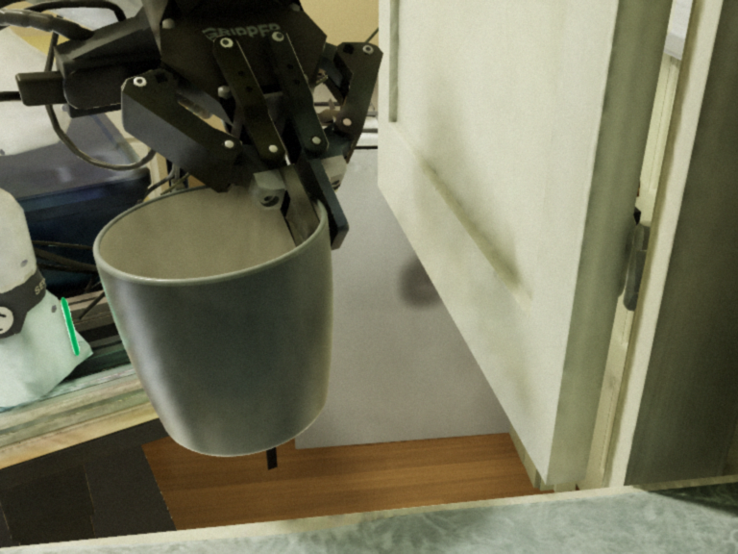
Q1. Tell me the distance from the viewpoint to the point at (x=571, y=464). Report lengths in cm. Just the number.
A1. 36.6

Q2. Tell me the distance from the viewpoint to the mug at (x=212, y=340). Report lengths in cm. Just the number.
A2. 30.2

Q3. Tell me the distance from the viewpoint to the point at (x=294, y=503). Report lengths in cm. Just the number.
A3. 204.8

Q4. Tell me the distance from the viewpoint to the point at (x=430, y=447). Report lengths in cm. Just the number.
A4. 222.9

